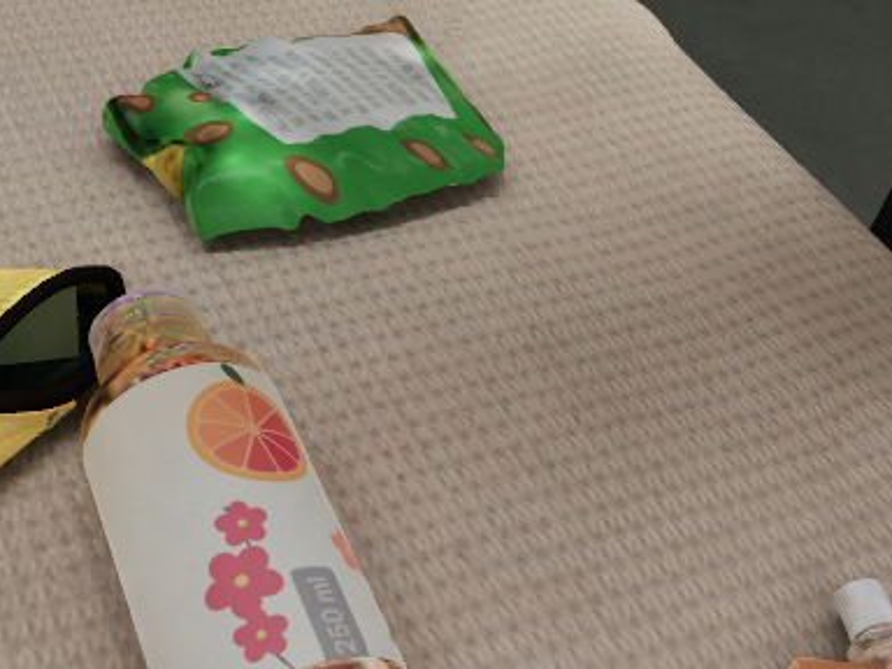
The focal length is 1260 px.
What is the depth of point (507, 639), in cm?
41.1
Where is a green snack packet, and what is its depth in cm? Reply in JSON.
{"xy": [319, 114], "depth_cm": 55.1}
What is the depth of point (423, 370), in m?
0.493
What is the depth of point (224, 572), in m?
0.339
